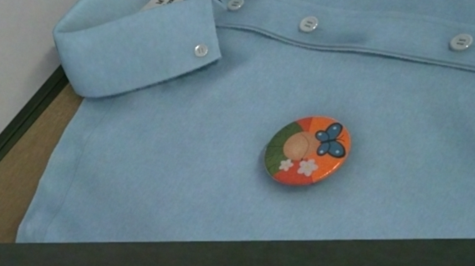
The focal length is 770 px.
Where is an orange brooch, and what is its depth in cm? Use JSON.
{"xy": [301, 142], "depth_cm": 37.7}
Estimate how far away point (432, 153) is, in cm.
35.9
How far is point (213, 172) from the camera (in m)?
0.402
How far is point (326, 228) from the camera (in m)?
0.356
